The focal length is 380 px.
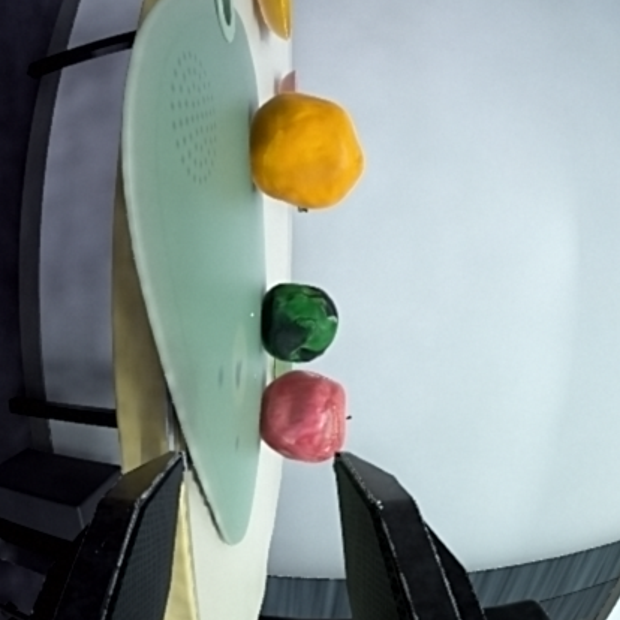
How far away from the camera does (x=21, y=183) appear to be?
2.785 ft

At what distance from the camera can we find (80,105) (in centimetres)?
85.8

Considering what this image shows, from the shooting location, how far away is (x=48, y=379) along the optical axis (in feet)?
2.934

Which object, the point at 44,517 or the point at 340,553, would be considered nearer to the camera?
the point at 44,517

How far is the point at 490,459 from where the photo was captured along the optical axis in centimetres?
90.8

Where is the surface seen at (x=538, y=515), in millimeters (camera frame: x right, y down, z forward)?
(745, 612, 918)

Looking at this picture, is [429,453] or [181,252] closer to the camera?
[181,252]

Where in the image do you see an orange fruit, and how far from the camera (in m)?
(291,160), 0.169 m

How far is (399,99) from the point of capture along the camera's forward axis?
865 mm

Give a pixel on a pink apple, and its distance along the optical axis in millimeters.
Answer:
(312, 403), 260 millimeters

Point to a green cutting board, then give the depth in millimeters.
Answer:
[213, 226], 116 millimeters

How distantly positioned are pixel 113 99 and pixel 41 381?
84.7 cm

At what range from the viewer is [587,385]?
900 mm

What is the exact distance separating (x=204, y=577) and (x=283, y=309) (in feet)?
0.522

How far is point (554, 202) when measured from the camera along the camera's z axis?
0.877 meters

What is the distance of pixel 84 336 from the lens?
88.9 centimetres

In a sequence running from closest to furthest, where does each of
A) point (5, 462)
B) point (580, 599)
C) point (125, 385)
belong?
point (125, 385) → point (5, 462) → point (580, 599)

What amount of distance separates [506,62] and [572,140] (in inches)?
11.49

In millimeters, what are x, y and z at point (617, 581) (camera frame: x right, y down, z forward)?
(1381, 1070, 931)

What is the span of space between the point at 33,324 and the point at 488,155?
4.381ft
